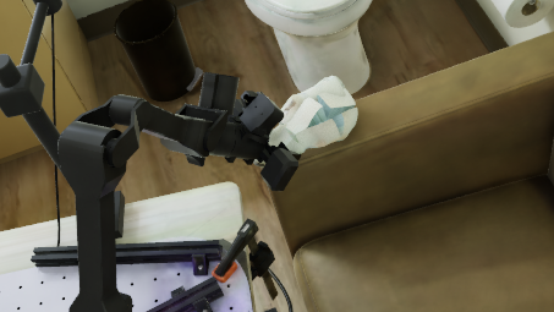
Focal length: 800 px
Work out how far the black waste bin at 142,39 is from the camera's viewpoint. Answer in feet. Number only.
8.5

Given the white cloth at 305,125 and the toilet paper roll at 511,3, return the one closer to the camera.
white cloth

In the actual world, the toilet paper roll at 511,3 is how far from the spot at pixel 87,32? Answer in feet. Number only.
5.1

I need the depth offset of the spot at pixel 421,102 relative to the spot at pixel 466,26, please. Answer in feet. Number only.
-3.5

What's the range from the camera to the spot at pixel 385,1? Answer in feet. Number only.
8.7

